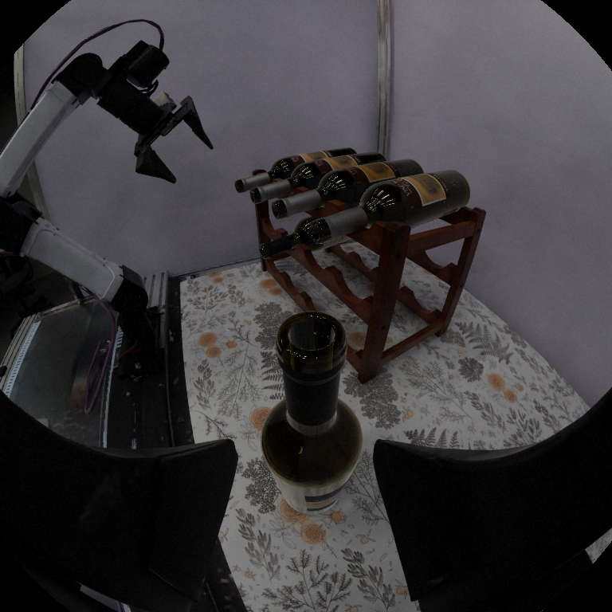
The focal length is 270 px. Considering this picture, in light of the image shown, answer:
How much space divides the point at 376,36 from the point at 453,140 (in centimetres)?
44.6

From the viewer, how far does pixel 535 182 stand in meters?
0.36

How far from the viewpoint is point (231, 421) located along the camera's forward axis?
37.3cm

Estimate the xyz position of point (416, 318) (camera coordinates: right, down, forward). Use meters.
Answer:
(0.243, 0.027, 0.550)

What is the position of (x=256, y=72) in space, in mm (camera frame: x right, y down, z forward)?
(-131, -611, 500)

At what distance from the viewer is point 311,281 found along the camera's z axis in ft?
2.19

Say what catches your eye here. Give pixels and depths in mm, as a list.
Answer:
- green wine bottle [330,449]: 144 mm
- brown wooden wine rack [469,223]: 342 mm

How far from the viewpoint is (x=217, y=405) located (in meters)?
0.40

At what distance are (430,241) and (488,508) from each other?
12.66 inches

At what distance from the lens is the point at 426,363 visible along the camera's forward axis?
17.77 inches

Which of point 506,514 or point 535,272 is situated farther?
point 535,272

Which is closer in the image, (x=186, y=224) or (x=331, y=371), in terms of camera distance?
(x=331, y=371)

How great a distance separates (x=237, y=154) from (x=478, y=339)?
2.473ft

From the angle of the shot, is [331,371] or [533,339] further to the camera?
[533,339]

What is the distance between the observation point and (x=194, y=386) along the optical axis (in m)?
0.42

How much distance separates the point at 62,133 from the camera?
37.2 cm

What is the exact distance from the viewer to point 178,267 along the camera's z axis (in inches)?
29.61

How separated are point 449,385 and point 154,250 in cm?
81.3
